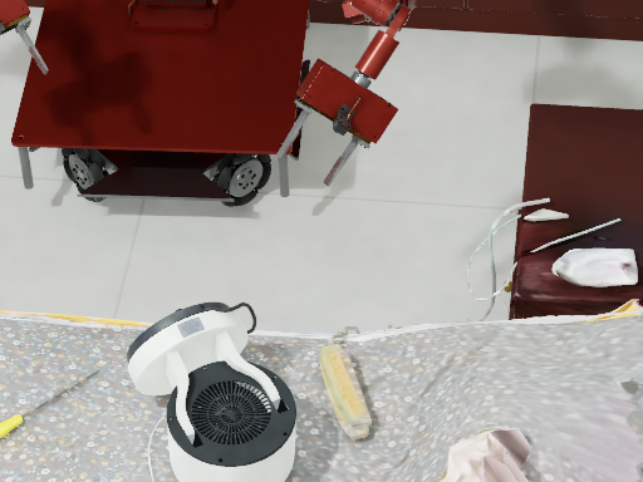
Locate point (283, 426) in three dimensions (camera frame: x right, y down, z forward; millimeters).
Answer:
(-60, 288, 3555)

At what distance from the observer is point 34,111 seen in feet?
15.191

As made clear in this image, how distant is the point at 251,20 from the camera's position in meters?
4.812

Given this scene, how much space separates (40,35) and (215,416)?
1.433 metres

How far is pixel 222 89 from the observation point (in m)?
4.660

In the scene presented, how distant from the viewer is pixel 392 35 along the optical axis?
3.953m

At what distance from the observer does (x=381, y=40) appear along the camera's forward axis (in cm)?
395.1

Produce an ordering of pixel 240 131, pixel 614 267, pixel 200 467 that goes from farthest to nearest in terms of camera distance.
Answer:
1. pixel 240 131
2. pixel 614 267
3. pixel 200 467

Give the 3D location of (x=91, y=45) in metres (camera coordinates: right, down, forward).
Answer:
(-0.481, -0.408, 4.769)

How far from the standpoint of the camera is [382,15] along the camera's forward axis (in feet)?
12.942

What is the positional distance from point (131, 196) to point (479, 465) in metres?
1.442

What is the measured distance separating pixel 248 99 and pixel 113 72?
0.967 ft

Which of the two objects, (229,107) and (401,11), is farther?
(229,107)

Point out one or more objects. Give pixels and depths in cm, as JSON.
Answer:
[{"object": "yellow power strip", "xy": [339, 369], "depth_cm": 375.5}, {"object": "yellow handled screwdriver", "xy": [11, 424], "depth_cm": 370.6}]

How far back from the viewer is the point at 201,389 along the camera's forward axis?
11.814ft

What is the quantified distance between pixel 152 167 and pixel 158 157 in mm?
32

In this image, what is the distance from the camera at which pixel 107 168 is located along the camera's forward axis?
15.672 feet

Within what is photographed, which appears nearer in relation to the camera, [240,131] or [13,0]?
[13,0]
